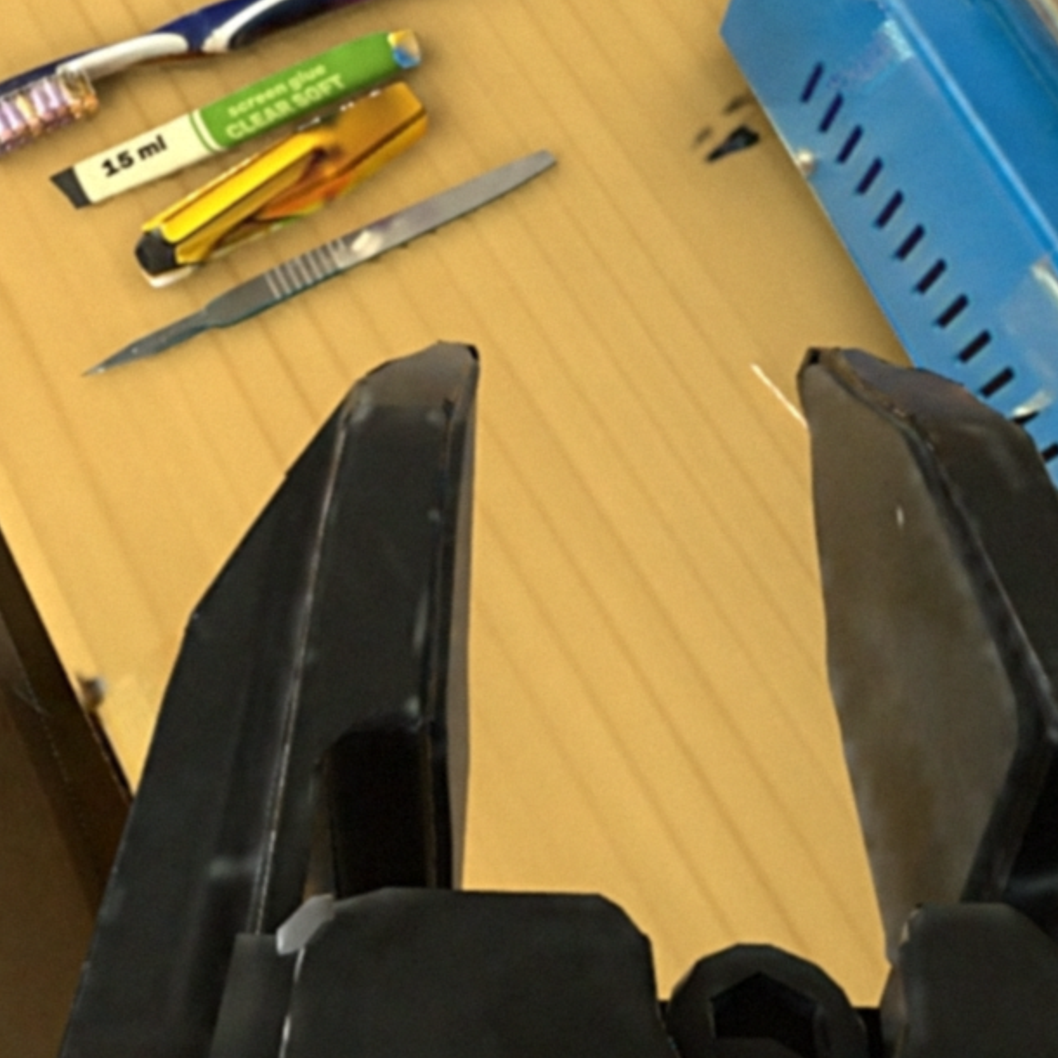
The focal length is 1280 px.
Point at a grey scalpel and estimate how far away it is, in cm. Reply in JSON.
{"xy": [382, 233], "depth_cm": 34.2}
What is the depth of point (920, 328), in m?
0.327
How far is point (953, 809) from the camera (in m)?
0.069
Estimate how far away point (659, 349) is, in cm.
33.9
